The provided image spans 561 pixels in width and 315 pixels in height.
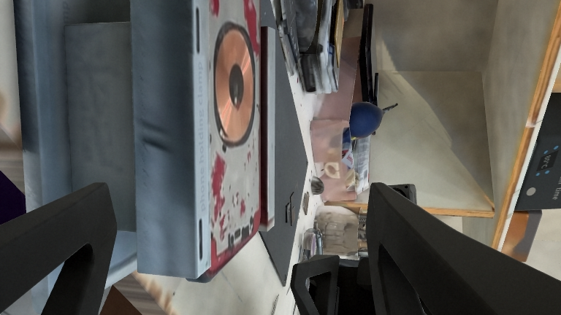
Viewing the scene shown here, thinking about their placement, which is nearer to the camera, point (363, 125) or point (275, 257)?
point (275, 257)

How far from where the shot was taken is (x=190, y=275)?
0.173 metres

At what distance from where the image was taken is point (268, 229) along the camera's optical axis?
25.8cm

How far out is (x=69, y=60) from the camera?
19.6 centimetres

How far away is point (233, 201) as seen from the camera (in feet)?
0.710

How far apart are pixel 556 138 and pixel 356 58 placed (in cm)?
31.7

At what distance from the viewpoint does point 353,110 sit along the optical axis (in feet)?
2.420

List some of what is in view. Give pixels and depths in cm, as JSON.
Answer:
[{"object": "blue dust blower", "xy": [368, 113], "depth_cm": 74.5}]

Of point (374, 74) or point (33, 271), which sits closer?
point (33, 271)

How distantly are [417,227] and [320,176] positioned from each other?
70.1cm

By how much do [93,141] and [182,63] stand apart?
0.193 feet

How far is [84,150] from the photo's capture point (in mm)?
199

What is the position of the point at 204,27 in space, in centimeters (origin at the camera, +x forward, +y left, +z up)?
(17.1, 2.7, 4.6)

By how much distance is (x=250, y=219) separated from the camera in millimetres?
240

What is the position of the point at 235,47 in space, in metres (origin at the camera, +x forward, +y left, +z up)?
(0.213, 0.020, 0.048)

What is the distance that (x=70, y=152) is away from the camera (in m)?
0.201

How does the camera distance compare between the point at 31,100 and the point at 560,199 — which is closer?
the point at 31,100

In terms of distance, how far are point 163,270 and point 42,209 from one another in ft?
0.302
